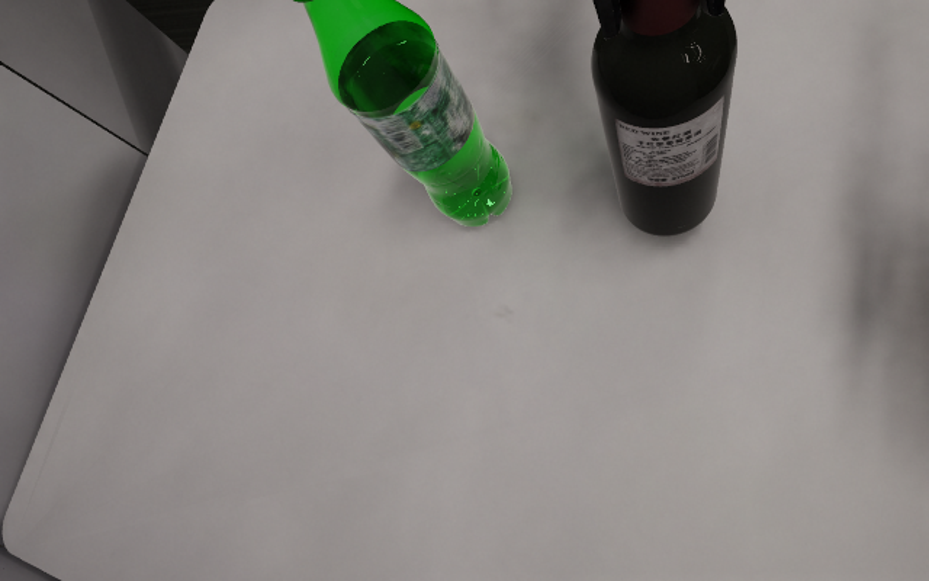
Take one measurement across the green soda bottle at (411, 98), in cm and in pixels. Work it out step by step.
True size ≈ 6.0 cm
Opposite edges: (364, 126), (455, 74)
Apparent size = √((455 − 364)² + (126 − 74)²) = 105 px
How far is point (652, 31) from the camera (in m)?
0.22
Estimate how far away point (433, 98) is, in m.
0.32
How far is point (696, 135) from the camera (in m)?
0.26
